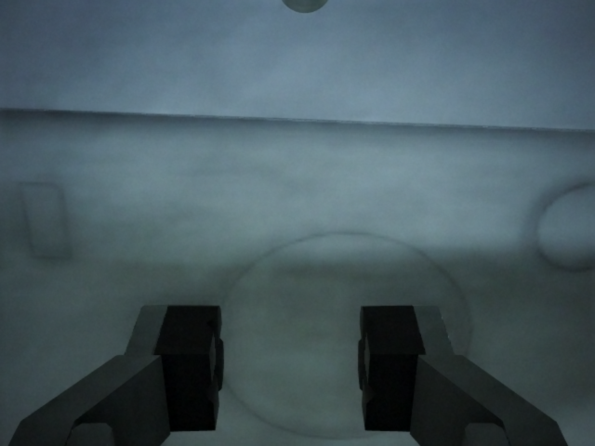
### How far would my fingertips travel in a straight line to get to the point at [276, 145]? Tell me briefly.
About 3.7 cm straight-line.

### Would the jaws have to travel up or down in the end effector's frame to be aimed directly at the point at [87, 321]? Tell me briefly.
It's down in the gripper's frame.

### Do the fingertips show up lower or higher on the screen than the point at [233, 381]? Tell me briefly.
In the image, the fingertips appear higher than the point at [233, 381].

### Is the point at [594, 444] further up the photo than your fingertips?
No.

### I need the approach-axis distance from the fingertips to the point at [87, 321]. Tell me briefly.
2.0 cm ahead.

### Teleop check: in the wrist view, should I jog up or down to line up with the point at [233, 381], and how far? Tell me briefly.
Move 3.2 cm down.

